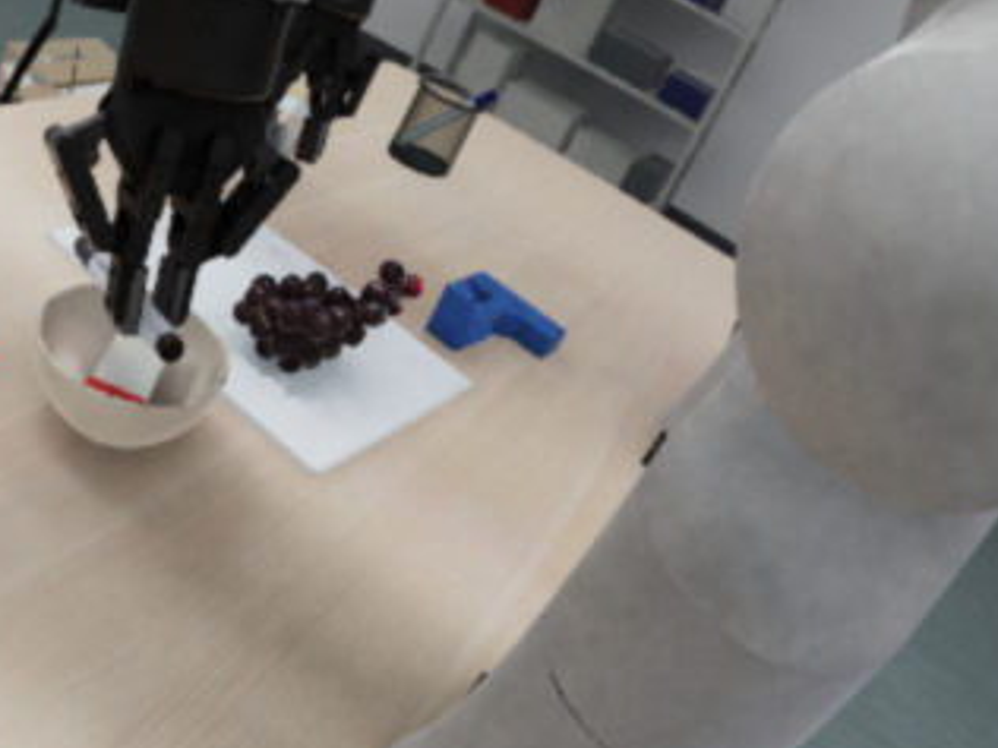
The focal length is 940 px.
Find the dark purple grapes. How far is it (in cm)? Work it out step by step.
Location: (323, 314)
Edge pixels: (249, 327), (404, 309)
Span in pixels = sqrt((404 - 249)**2 + (327 - 309)**2) = 156 px
Real span ~ 10.8 cm
Depth = focal length * real span / span in pixels = 940 * 10.8 / 156 = 65.1 cm
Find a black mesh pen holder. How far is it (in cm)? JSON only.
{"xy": [431, 121], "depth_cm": 109.7}
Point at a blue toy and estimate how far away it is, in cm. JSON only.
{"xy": [465, 326], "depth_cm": 78.1}
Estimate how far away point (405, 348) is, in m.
0.76
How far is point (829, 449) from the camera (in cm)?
17.6
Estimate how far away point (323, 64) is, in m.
0.72
